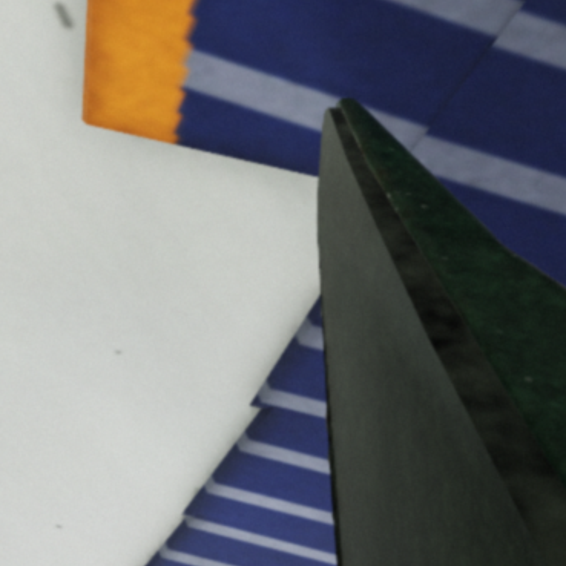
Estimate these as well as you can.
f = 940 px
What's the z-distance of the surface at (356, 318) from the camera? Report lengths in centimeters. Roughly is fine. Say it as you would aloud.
seven centimetres

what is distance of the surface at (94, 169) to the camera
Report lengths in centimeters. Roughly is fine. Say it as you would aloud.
sixteen centimetres

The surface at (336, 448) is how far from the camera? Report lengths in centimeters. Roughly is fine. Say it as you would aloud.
eight centimetres

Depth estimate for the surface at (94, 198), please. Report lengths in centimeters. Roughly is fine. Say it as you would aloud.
seventeen centimetres

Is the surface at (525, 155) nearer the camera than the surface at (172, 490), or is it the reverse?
the surface at (525, 155)

